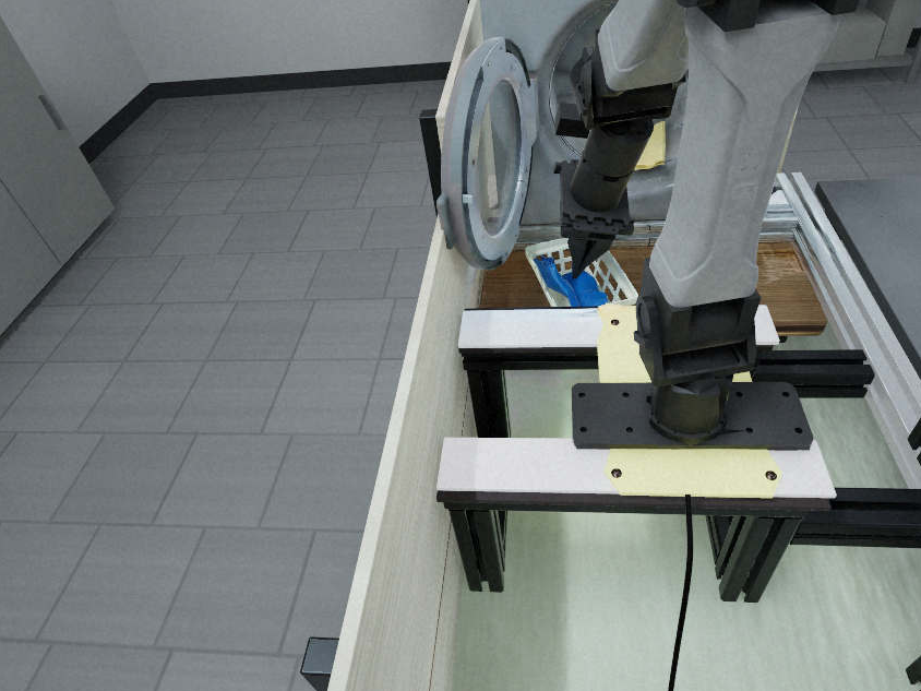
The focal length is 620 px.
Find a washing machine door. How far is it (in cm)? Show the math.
Pixel: (478, 194)
Edges: (470, 266), (504, 38)
Size in pixels = sqrt((504 - 470)^2 + (266 - 38)^2) = 231 px
Physical size ≈ 23.3 cm
Depth = focal length * physical size / size in pixels = 620 * 23.3 / 231 = 62.5 cm
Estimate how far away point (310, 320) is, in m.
2.200
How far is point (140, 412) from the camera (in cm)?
196.3
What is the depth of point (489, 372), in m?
0.696
